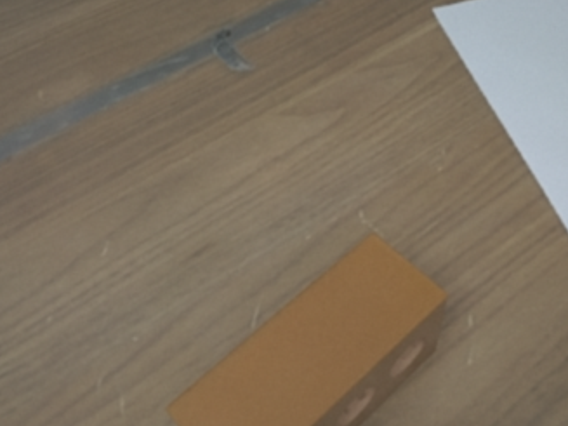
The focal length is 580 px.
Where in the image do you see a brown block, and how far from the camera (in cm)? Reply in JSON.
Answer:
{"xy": [358, 357], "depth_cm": 19.4}

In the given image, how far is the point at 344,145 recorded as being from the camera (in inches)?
12.69

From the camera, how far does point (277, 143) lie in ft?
1.080

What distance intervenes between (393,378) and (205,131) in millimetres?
186

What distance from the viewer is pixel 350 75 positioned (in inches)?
13.95

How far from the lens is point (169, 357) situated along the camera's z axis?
26.2 cm

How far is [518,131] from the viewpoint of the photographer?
310 millimetres

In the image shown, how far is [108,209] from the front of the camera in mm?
316

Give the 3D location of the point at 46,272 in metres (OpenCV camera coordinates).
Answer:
(-0.118, 0.030, 0.297)

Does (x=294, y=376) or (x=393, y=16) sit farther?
(x=393, y=16)

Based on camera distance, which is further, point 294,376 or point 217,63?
point 217,63

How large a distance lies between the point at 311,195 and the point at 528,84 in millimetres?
145

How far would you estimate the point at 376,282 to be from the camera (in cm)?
21.0

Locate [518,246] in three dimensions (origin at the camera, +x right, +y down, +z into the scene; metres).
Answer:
(0.113, 0.016, 0.271)

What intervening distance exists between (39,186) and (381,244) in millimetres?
207

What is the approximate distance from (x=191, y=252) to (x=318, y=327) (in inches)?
4.31

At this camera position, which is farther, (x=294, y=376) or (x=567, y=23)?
(x=567, y=23)

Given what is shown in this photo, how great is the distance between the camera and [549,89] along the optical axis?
324 millimetres
